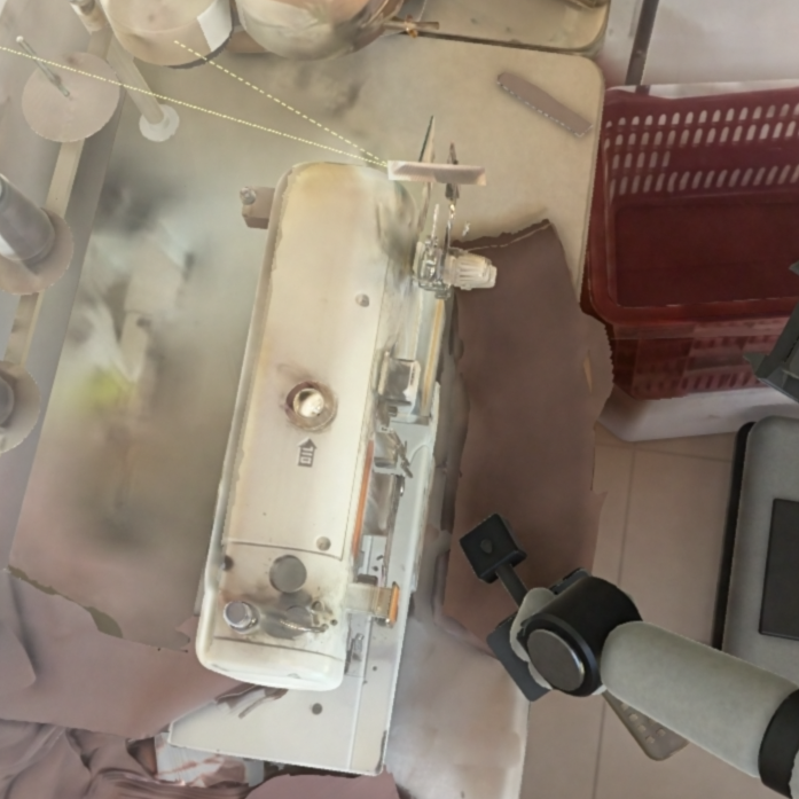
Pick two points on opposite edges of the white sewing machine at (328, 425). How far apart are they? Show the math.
Actual size ~ 49.9 cm
Edges: (280, 762), (366, 166)
Apparent size = sqrt((366 - 280)**2 + (762 - 166)**2) = 602 px
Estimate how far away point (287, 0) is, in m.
0.995
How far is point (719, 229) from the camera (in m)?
2.057
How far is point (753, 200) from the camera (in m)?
2.054
